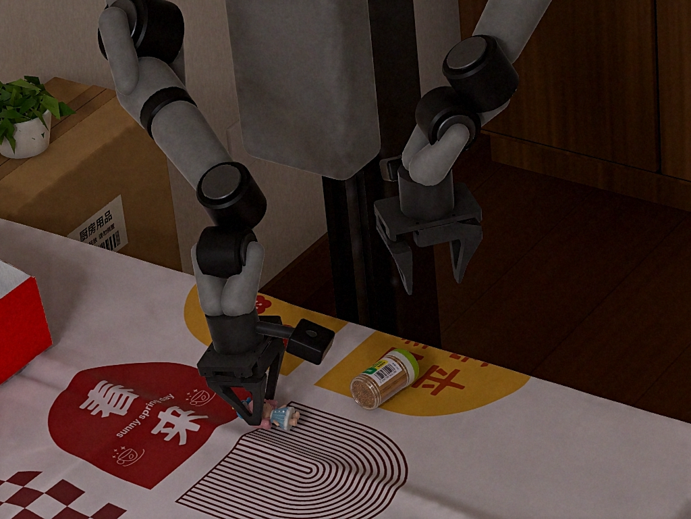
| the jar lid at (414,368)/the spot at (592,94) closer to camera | the jar lid at (414,368) |
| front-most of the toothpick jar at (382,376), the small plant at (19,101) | the toothpick jar |
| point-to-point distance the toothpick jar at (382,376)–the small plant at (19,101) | 3ft |
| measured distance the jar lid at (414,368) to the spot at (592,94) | 6ft |
